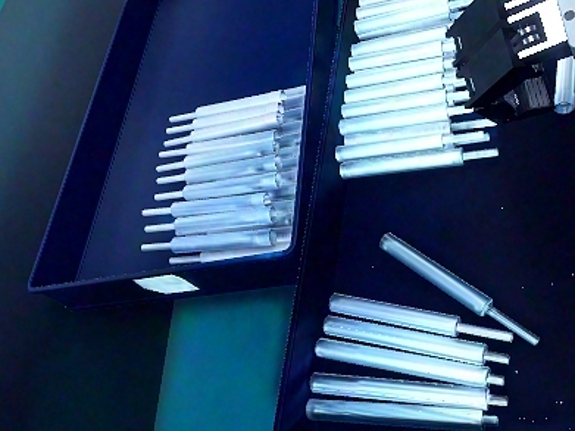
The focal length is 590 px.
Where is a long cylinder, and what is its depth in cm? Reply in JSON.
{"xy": [450, 390], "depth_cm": 42.1}
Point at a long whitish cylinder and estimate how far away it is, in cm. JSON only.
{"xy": [363, 306], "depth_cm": 48.3}
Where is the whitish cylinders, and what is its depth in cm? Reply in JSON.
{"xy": [250, 137], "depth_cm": 60.3}
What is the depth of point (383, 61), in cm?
60.5
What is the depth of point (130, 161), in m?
0.74
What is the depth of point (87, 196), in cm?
70.8
